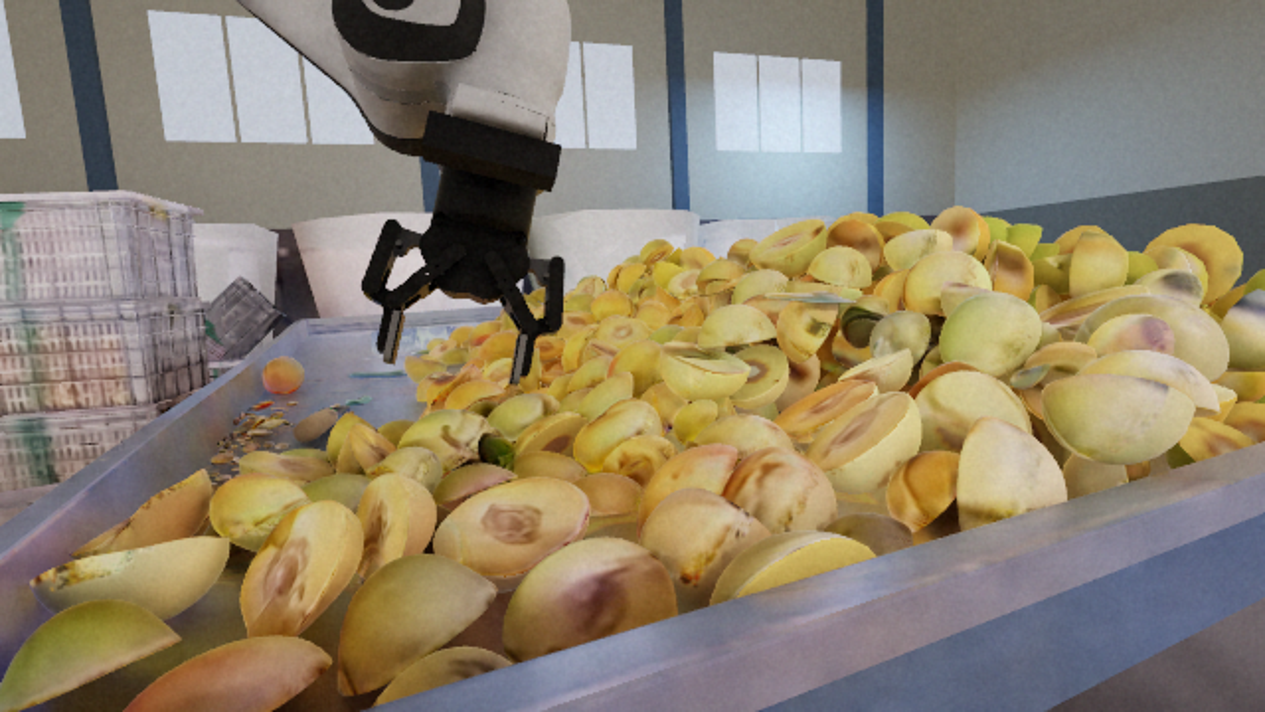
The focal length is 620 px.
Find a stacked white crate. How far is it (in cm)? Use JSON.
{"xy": [64, 246], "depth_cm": 148.5}
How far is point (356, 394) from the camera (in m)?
0.851
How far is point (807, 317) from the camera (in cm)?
41.2
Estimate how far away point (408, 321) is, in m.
2.253
